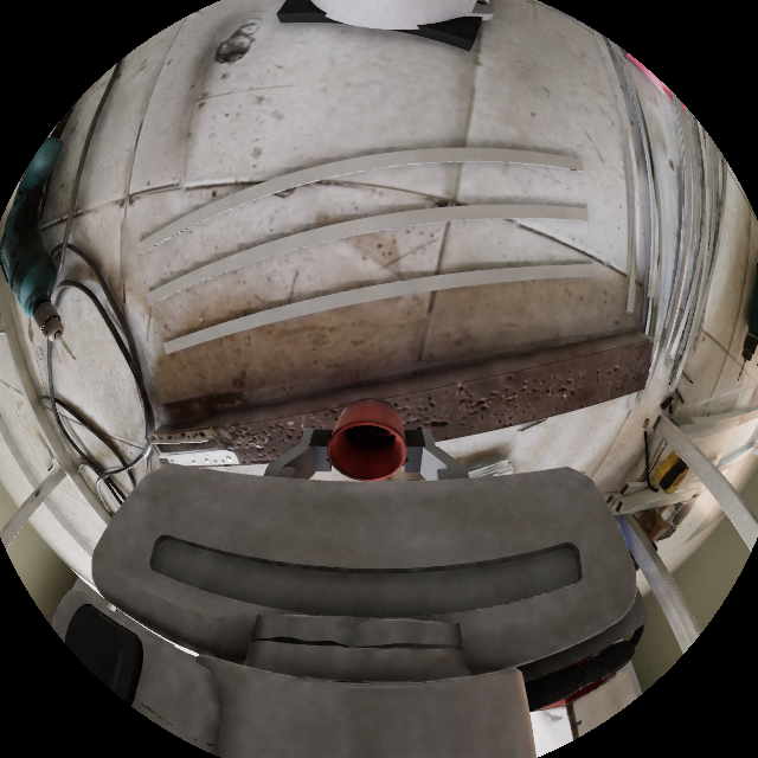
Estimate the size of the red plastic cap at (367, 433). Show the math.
True span ≈ 4.5 cm
Edges: (367, 397), (367, 480)
Span in the image = 480 - 397 = 83 px
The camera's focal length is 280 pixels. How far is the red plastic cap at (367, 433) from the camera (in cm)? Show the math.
Depth = focal length × true span / span in the image = 280 × 4.5 / 83 = 15.2 cm
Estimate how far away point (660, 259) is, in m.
0.175
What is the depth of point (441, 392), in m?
0.215
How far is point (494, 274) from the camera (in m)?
0.202
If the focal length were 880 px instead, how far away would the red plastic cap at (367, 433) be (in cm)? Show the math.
Depth = focal length × true span / span in the image = 880 × 4.5 / 83 = 47.7 cm
